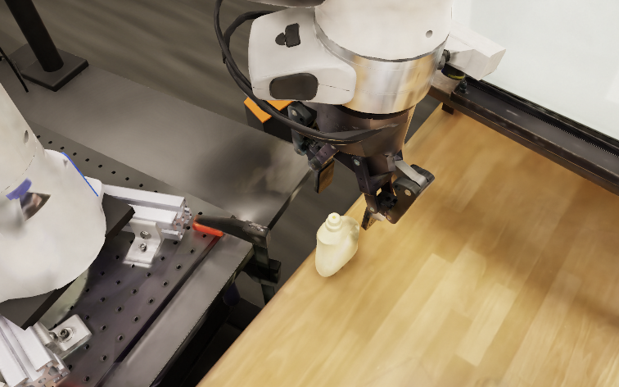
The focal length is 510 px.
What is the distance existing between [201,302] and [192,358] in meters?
0.641

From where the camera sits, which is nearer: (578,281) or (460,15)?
(460,15)

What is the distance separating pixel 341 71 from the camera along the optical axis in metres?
0.312

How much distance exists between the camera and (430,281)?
1.990 ft

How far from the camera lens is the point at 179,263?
24.14 inches

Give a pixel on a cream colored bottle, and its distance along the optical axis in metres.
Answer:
(338, 245), 0.569 metres

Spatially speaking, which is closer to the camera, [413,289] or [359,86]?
[359,86]

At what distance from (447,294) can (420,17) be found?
393mm

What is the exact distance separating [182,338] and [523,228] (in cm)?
44.0

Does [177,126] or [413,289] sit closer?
[413,289]

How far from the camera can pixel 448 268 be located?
0.616 meters

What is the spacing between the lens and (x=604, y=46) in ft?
1.498

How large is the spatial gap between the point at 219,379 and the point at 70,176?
26.9cm

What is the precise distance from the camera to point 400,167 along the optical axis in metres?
0.408

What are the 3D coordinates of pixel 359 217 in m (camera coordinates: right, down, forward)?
(0.065, 0.032, 0.667)

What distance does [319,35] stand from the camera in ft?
1.048

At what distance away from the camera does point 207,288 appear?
61.1 cm

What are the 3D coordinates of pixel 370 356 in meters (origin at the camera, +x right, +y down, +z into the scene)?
(0.067, 0.178, 0.555)
